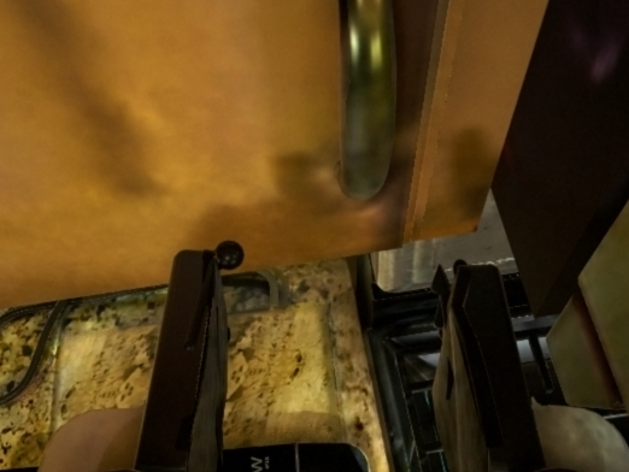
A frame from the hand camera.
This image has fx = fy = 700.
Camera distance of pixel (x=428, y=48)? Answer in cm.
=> 14.9
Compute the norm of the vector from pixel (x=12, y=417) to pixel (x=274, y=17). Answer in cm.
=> 70.8
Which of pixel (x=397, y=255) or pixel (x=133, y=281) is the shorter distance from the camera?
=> pixel (x=133, y=281)
